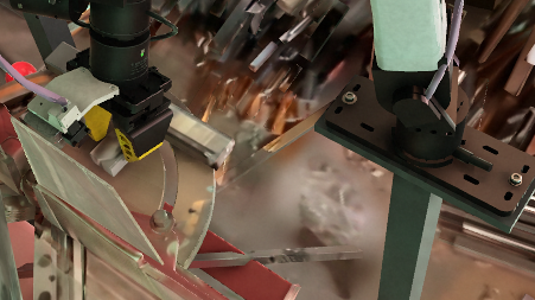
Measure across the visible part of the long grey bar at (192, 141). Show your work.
Actual size ≈ 3.7 cm
Edge pixels: (186, 152), (204, 122)
Size in pixels = sqrt((204 - 186)^2 + (152 - 122)^2) = 35 px
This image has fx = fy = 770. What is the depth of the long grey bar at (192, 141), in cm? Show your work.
Depth = focal length * actual size / size in pixels = 770 * 3.7 / 35 = 81.4 cm
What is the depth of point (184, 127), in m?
0.81
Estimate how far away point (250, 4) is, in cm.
171.3
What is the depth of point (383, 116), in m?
0.78
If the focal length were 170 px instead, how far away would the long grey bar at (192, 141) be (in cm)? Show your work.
Depth = focal length * actual size / size in pixels = 170 * 3.7 / 35 = 18.0 cm
